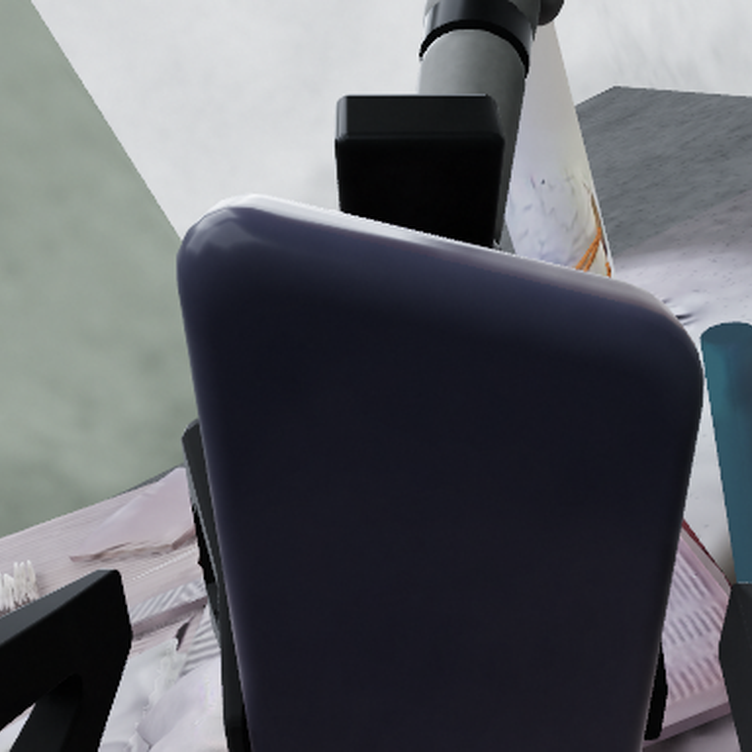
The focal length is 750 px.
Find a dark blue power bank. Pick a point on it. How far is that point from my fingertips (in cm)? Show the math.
Where the fingertips would meet: at (426, 608), depth ≈ 11.2 cm
Dark blue power bank: at (492, 578), depth ≈ 12.4 cm
Ahead = object depth − fingertip depth = 12.4 − 11.2 = 1.2 cm
Right of the fingertips ≈ 1.1 cm
Down from the fingertips ≈ -0.1 cm
Total distance = √(ahead² + right² + down²) = √(1.2² + 1.1² + (-0.1)²) = 1.6 cm
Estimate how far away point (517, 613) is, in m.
0.13
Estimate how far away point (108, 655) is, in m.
0.11
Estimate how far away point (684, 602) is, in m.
0.40
